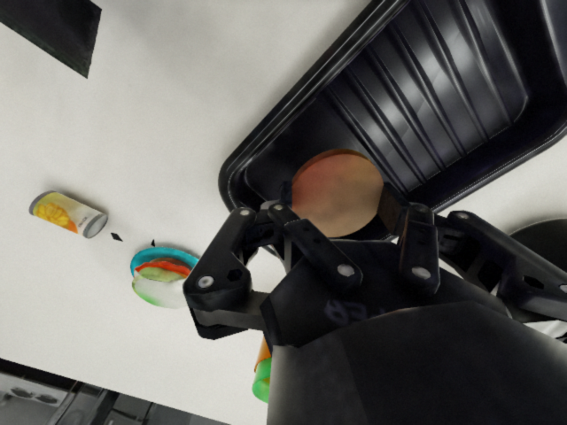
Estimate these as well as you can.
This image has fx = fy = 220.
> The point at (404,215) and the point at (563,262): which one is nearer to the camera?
The point at (404,215).
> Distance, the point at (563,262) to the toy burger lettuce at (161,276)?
~36.0 cm.
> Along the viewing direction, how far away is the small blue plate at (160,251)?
~25.0 cm.
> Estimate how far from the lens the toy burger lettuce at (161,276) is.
~23.6 cm.
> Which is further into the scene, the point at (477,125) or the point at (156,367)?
The point at (156,367).
